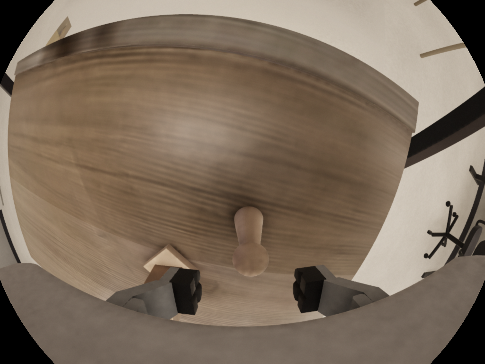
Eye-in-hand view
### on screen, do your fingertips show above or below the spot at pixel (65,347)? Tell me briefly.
In the frame, the fingertips are above the spot at pixel (65,347).

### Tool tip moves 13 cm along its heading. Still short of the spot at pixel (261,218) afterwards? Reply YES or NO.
NO

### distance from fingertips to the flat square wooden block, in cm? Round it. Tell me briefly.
My estimate: 10 cm.

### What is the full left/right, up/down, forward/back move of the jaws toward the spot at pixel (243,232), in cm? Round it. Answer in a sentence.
You'd move 0 cm left, 2 cm up and 3 cm forward.

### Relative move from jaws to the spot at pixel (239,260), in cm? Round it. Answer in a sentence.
It needs 0 cm left, 1 cm up and 1 cm forward.

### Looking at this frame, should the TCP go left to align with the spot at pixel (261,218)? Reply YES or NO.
NO

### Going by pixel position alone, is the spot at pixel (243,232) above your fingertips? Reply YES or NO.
YES.

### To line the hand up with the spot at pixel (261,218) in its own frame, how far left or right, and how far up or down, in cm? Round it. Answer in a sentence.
Aligning the claw with the spot at pixel (261,218) in the gripper's frame takes 1 cm right and 2 cm up.

